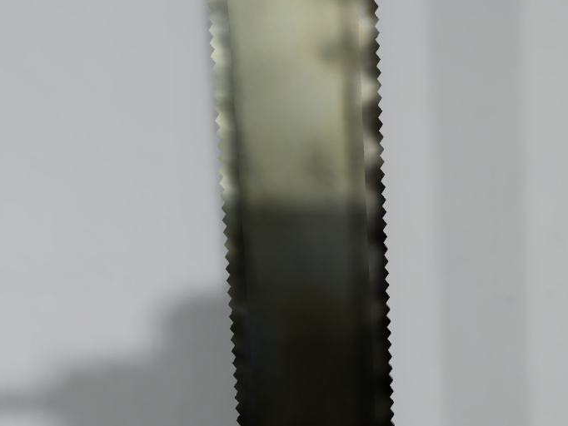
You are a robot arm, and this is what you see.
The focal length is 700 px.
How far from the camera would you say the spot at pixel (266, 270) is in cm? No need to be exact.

8 cm.

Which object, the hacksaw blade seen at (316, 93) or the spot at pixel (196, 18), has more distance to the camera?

The spot at pixel (196, 18).

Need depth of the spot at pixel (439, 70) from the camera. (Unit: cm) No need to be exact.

14 cm.

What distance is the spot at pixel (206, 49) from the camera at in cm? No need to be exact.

14 cm.

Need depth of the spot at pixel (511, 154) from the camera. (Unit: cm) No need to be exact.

14 cm.

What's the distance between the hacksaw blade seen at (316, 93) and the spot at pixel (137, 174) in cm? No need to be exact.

8 cm.

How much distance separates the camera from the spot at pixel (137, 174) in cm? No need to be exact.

15 cm.

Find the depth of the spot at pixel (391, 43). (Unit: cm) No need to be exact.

14 cm.

